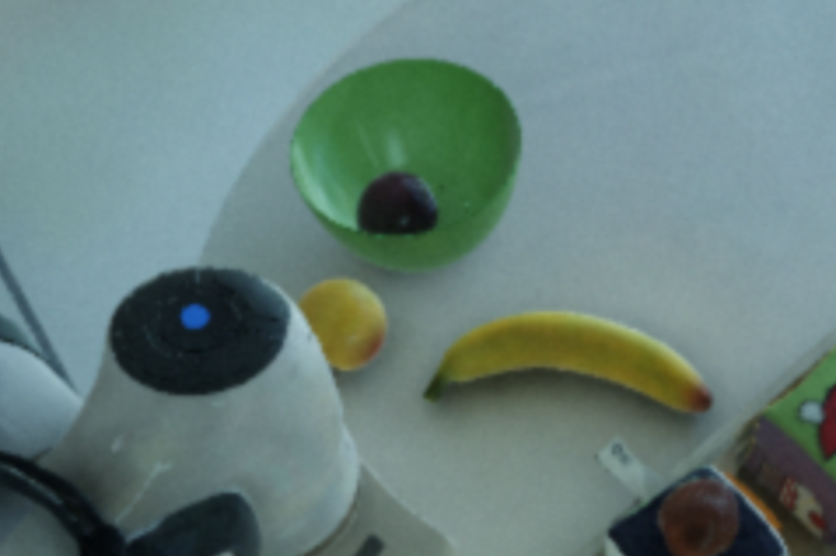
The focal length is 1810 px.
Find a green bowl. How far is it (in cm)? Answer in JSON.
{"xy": [341, 148], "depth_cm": 124.4}
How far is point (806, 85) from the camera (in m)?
1.322
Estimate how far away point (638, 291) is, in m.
1.219
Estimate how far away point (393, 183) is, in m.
1.211
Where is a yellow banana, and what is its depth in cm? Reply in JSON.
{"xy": [578, 340], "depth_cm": 114.9}
